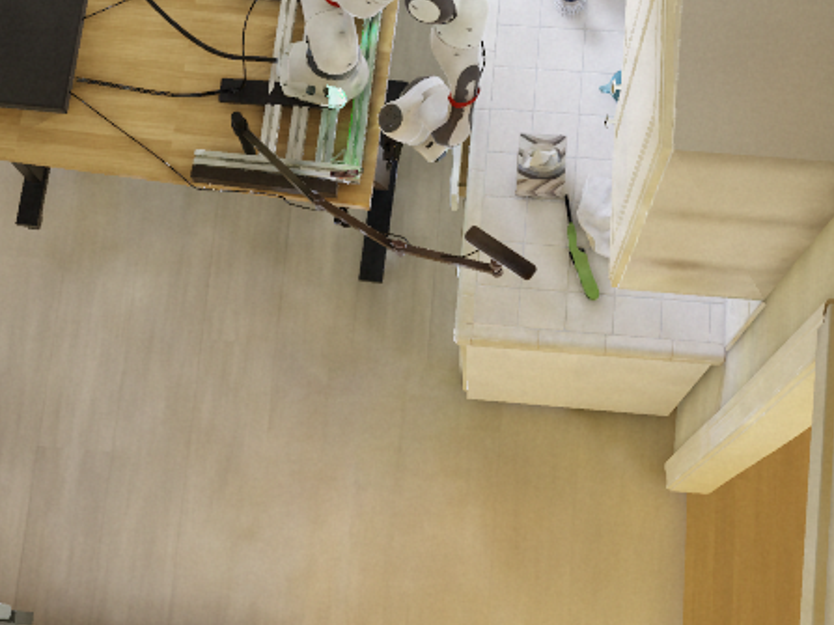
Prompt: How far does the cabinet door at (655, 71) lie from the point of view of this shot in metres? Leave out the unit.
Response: 2.35

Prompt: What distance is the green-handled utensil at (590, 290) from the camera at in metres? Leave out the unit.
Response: 3.56

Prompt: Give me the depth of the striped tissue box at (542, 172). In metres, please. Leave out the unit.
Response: 3.52

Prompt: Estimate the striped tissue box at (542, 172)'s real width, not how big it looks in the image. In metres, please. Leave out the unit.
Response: 0.11

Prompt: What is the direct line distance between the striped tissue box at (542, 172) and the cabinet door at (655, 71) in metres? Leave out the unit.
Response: 1.18

